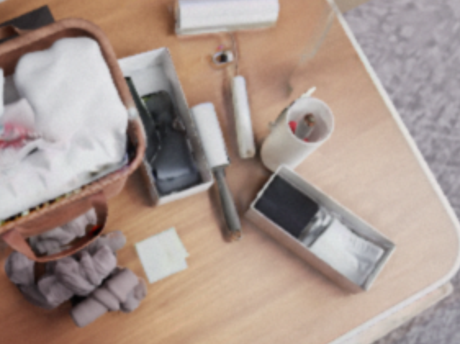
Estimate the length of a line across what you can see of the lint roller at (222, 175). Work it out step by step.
True size ≈ 21.8 cm
Edges: (199, 103), (242, 235)
Size in pixels = √((242 - 199)² + (235 - 103)²) = 139 px
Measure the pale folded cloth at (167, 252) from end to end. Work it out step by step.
True size ≈ 7.3 cm
Edges: (142, 263), (184, 245)
Size in pixels = √((184 - 142)² + (263 - 245)²) = 46 px
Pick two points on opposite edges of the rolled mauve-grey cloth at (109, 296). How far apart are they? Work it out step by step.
True size ≈ 11.1 cm
Edges: (75, 322), (136, 277)
Size in pixels = √((136 - 75)² + (322 - 277)²) = 76 px
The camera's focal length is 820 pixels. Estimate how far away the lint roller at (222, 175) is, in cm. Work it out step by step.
Distance from the camera = focal length · true size / size in pixels = 820 · 21.8 / 139 = 128.6 cm
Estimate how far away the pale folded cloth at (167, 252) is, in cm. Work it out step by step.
Distance from the camera = focal length · true size / size in pixels = 820 · 7.3 / 46 = 130.1 cm
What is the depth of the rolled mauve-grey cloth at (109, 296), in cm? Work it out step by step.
Distance from the camera = focal length · true size / size in pixels = 820 · 11.1 / 76 = 119.8 cm
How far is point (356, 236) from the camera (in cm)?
130.0
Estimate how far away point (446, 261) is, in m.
1.347
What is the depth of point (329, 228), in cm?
129.7
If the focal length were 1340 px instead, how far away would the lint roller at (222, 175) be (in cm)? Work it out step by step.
Distance from the camera = focal length · true size / size in pixels = 1340 · 21.8 / 139 = 210.2 cm
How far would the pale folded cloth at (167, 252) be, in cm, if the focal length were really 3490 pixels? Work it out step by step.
Distance from the camera = focal length · true size / size in pixels = 3490 · 7.3 / 46 = 553.8 cm
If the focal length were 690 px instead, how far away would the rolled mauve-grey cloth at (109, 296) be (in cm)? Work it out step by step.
Distance from the camera = focal length · true size / size in pixels = 690 · 11.1 / 76 = 100.8 cm
